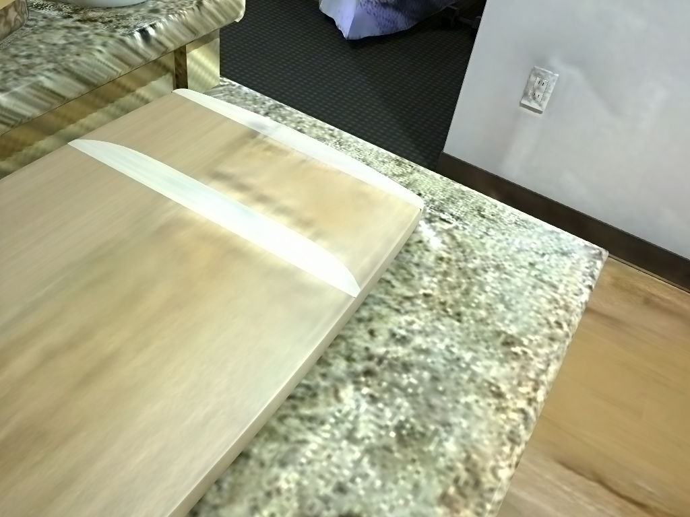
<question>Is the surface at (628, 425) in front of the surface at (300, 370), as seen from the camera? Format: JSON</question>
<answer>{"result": false}</answer>
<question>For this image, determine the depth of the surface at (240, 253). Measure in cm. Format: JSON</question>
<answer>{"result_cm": 53}</answer>
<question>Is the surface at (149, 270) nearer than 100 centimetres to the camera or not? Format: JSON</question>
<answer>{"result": true}</answer>
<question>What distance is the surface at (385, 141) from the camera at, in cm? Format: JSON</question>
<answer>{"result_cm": 223}</answer>
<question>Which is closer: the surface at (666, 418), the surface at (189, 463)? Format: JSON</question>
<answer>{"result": "surface at (189, 463)"}</answer>
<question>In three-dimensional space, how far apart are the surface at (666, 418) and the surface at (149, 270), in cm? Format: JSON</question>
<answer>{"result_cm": 145}</answer>
